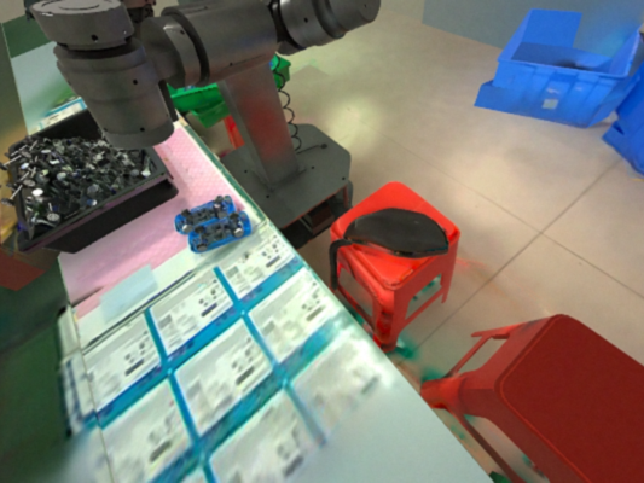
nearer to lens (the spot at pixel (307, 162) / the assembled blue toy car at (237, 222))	The assembled blue toy car at (237, 222).
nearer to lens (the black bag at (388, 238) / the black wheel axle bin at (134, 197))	The black wheel axle bin.
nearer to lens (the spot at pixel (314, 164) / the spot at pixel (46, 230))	The spot at pixel (46, 230).
